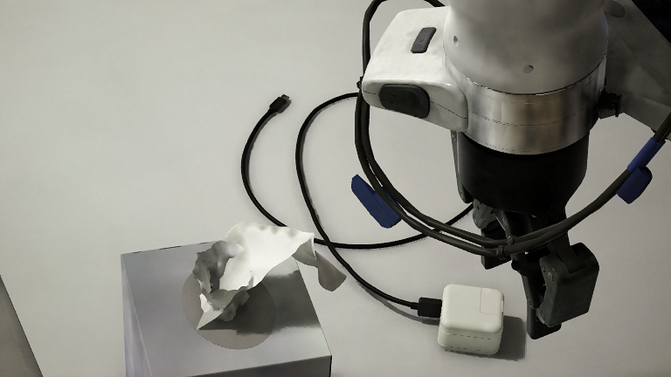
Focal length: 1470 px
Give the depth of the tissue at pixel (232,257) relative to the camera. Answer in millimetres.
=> about 907 mm
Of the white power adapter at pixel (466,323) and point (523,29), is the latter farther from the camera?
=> no
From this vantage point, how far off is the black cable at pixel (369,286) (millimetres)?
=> about 1096 mm
